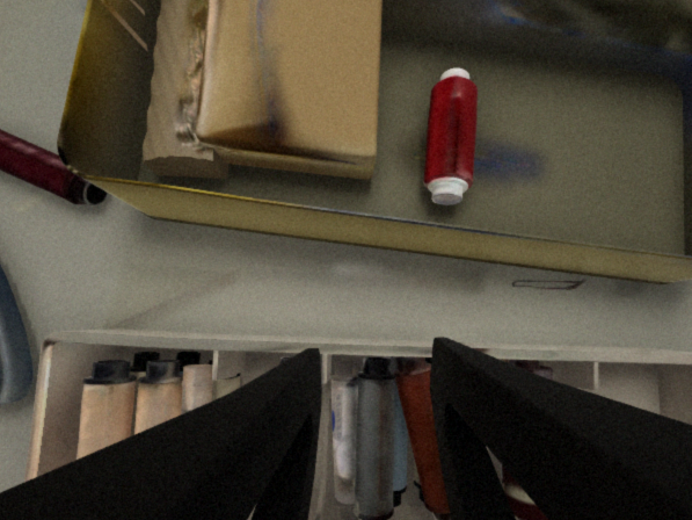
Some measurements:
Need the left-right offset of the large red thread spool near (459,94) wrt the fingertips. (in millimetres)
Right by 37mm.
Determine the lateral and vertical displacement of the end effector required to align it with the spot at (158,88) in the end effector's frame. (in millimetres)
Left by 90mm, up by 69mm.
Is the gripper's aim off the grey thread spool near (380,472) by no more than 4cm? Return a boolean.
False
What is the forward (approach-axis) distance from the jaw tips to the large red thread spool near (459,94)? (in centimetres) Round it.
Approximately 10cm.
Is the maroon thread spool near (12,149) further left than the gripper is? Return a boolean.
True
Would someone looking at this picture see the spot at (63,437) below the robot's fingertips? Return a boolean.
True.
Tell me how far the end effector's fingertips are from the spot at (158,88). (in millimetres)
Approximately 152mm.
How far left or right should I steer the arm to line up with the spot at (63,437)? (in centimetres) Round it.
Left by 11cm.
